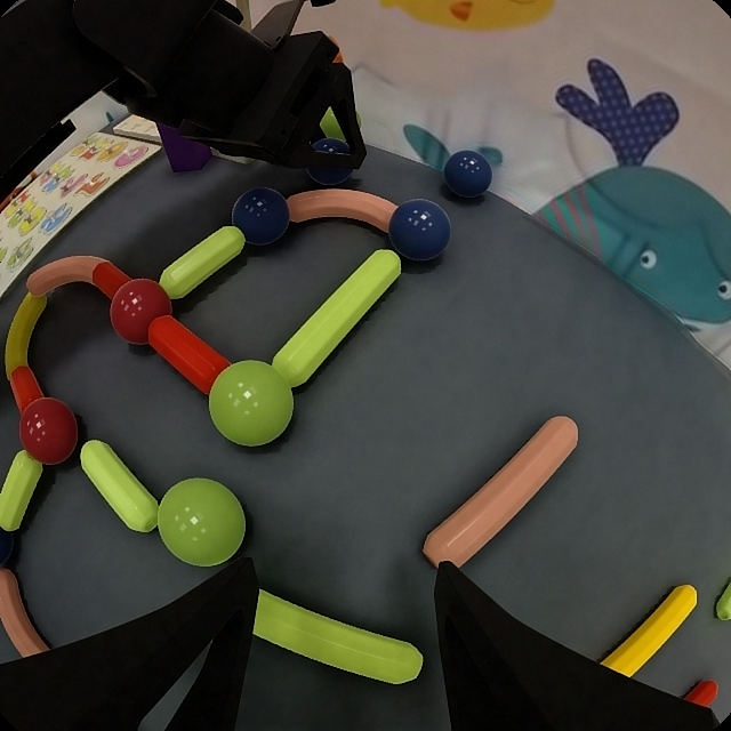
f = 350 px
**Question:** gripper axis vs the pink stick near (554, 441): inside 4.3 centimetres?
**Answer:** no

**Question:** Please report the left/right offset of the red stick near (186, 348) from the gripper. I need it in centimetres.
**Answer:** left 7.4 centimetres

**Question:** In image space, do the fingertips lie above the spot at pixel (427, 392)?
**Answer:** no

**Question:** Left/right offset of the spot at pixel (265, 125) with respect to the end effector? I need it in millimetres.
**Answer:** left 37 millimetres

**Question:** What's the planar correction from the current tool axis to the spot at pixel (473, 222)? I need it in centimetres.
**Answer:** right 7.9 centimetres; up 12.2 centimetres

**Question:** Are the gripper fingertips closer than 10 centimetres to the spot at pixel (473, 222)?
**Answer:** no

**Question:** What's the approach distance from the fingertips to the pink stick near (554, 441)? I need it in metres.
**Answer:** ~0.054 metres

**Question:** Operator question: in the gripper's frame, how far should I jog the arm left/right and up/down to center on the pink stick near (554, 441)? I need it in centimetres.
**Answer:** right 8.7 centimetres; up 1.3 centimetres

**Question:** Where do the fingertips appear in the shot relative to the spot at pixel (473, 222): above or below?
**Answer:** below

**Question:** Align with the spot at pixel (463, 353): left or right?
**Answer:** right

